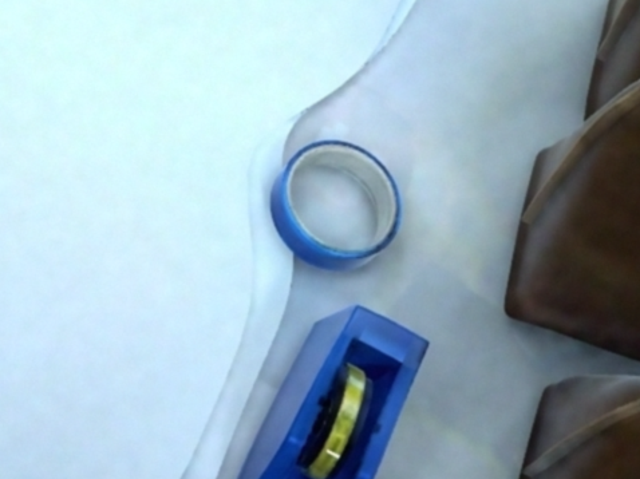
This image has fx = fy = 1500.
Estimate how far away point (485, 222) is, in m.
1.140
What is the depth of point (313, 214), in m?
1.122
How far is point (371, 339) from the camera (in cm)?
101.0
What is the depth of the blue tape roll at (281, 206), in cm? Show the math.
Actual size: about 9.3 cm
Edge pixels: (289, 160), (380, 251)
Size in pixels = sqrt((380 - 289)^2 + (251 - 160)^2) = 129 px
Depth = focal length * actual size / size in pixels = 1500 * 9.3 / 129 = 108.1 cm
